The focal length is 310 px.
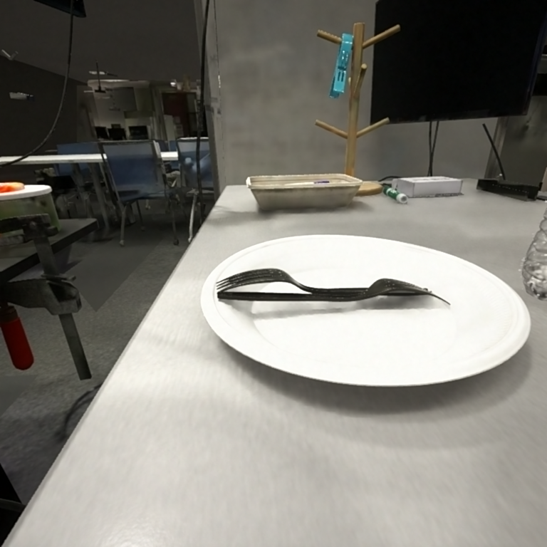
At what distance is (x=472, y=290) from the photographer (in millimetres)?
238

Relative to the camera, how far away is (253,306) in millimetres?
258

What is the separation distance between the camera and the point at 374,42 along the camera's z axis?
2.222 ft

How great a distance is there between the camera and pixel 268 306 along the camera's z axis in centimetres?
25.7

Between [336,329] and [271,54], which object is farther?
[271,54]

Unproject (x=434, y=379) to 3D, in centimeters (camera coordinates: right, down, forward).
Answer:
(7.2, 4.8, 14.1)

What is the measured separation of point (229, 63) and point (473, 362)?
4.902 feet

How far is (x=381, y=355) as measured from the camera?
19.8 cm

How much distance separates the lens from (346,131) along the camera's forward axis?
4.679ft

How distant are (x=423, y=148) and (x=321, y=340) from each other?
1562 mm

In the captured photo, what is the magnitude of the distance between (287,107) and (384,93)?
44.3cm

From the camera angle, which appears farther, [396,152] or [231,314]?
[396,152]

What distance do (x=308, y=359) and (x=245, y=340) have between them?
3.6 cm

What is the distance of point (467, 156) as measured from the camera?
1.498 metres

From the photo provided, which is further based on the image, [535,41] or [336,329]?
[535,41]

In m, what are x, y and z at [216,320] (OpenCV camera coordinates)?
(-0.035, 0.029, 0.194)

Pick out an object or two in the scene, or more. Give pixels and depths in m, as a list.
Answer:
- small white box [431,189]: 0.701 m
- blue clip [345,50]: 0.677 m
- long black block [530,190]: 0.648 m
- tray [307,194]: 0.584 m
- black plastic fork [383,288]: 0.240 m
- wooden mug tree [359,33]: 0.668 m

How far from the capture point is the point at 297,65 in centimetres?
131.5
